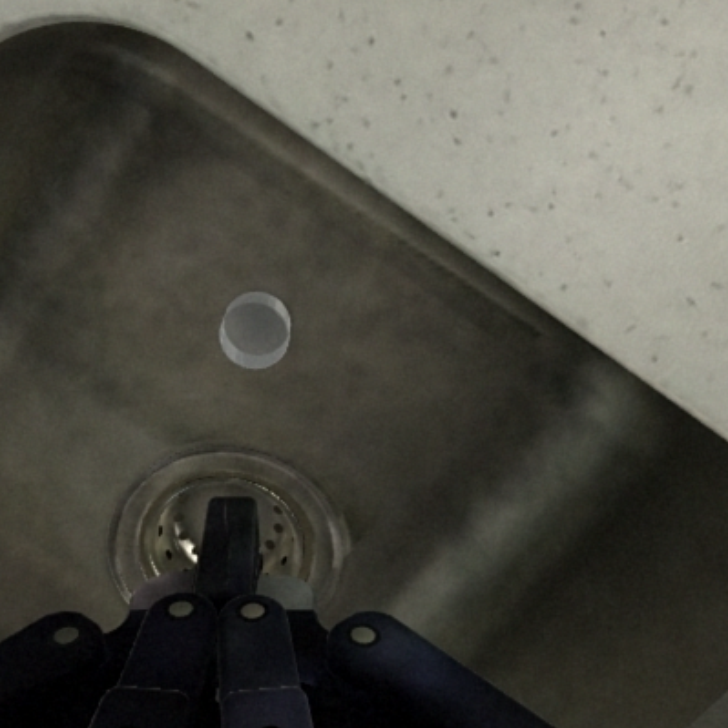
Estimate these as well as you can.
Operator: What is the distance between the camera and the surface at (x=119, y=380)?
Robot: That's 13.0 inches.
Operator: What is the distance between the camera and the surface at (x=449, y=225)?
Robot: That's 6.7 inches.
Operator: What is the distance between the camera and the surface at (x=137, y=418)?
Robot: That's 13.3 inches.
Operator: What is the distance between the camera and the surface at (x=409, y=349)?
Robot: That's 13.2 inches.
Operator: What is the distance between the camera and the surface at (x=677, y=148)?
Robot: That's 6.6 inches.
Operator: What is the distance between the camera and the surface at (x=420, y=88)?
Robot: That's 6.3 inches.
